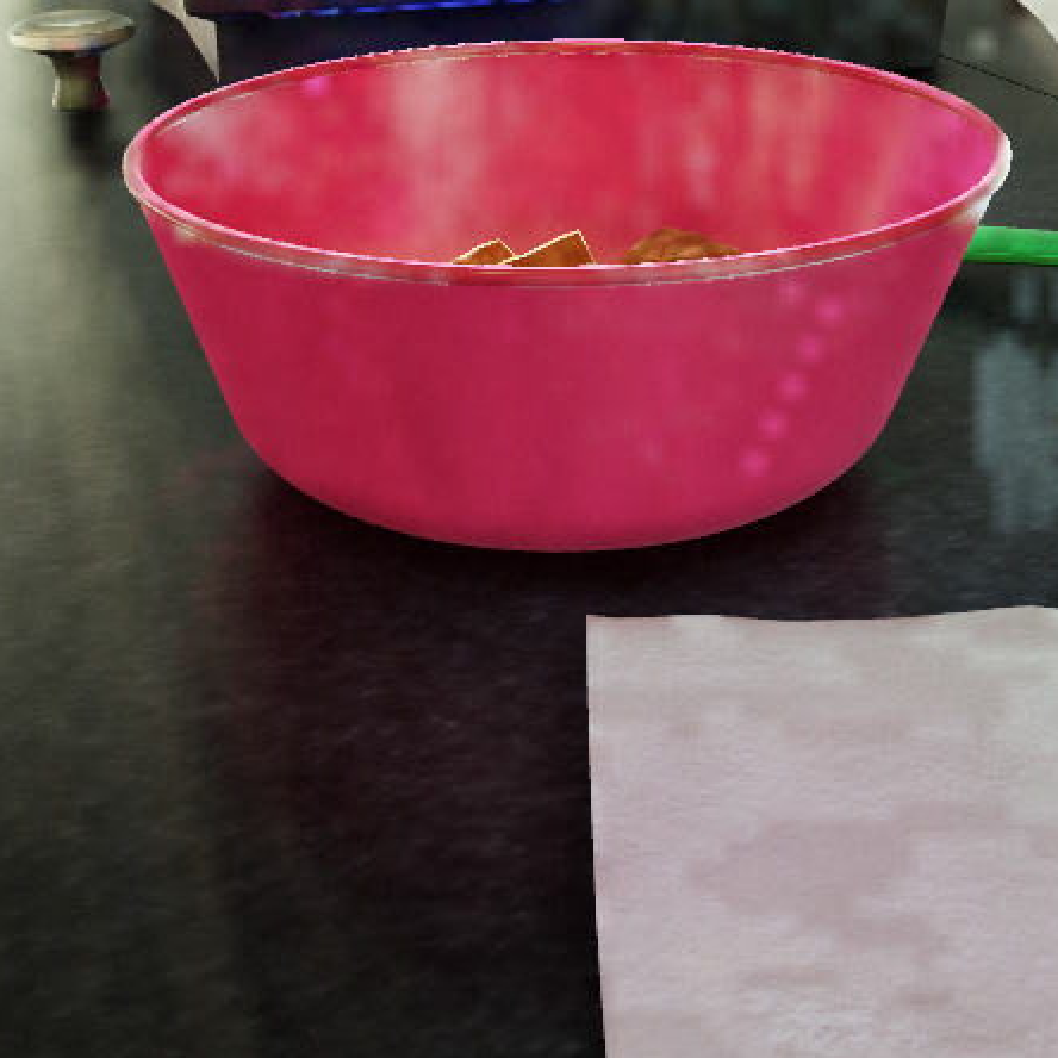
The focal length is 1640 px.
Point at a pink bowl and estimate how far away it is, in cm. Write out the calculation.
Position in the image: (732, 346)
Edges: (181, 296), (946, 296)
Span in pixels = 946 - 181 = 765 px
True span ≈ 9.4 cm
Distance = focal length × true span / span in pixels = 1640 × 9.4 / 765 = 20.2 cm
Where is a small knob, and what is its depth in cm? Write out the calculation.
Position in the image: (60, 32)
Edges: (72, 9), (72, 111)
Span in pixels = 111 - 9 = 102 px
True span ≈ 2.6 cm
Distance = focal length × true span / span in pixels = 1640 × 2.6 / 102 = 41.8 cm
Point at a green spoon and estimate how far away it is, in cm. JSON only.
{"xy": [1047, 251], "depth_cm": 29.0}
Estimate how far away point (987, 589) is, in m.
0.207
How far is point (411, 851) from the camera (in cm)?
16.5
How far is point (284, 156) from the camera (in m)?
0.265
